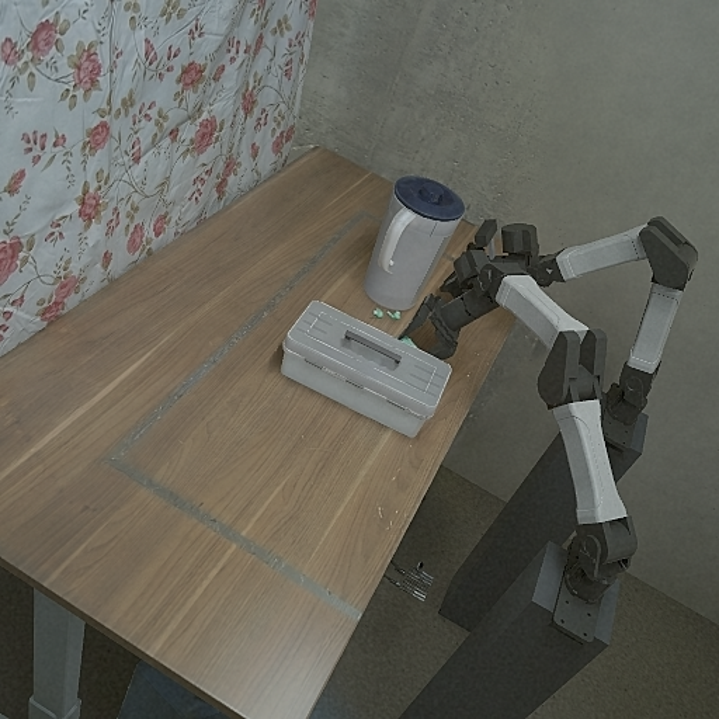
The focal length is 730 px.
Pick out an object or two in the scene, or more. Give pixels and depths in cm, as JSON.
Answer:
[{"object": "storage case", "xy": [374, 361], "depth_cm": 136.9}, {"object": "pitcher", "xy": [414, 260], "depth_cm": 155.4}, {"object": "blue lid", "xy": [430, 200], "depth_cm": 151.3}]

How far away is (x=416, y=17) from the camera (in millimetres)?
1842

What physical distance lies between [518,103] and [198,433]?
1188 millimetres

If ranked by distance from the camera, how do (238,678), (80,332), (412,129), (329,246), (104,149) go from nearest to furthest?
(238,678) < (104,149) < (80,332) < (329,246) < (412,129)

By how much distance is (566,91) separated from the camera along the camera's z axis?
1.78 meters

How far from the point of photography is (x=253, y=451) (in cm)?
125.6

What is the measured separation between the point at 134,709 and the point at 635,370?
1247mm

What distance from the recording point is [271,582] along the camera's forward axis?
109.0 centimetres

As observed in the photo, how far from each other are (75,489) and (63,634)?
0.22 meters

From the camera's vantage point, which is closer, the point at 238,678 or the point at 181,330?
the point at 238,678

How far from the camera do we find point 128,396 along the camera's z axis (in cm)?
126.1

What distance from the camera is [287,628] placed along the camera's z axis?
1046 mm

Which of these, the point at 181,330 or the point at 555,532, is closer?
the point at 181,330

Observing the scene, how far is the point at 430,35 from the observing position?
1.85 metres

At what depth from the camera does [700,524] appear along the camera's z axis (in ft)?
7.42

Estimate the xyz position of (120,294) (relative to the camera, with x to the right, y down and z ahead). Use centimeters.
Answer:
(-47.1, -12.8, 143.7)

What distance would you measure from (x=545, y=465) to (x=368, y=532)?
683 mm

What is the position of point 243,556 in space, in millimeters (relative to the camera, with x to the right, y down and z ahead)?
(-175, 299, 1106)
